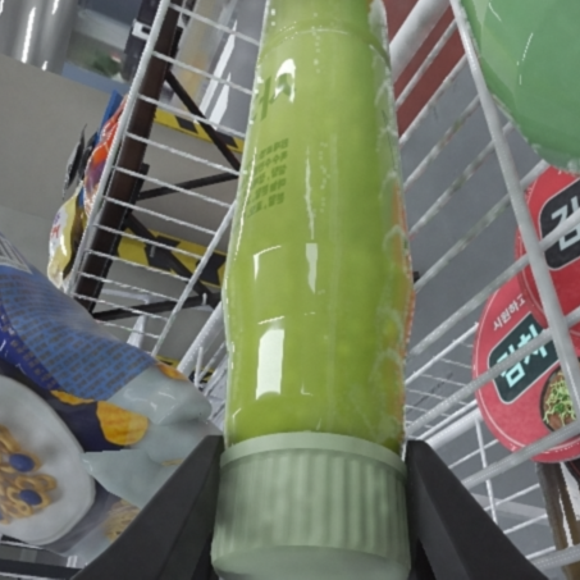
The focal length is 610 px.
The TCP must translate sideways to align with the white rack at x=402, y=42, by 3.9 cm to the right.
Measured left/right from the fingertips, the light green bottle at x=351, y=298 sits 0.6 cm to the right.
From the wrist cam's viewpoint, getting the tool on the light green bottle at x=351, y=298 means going up.
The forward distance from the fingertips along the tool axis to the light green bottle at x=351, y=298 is 1.5 cm.
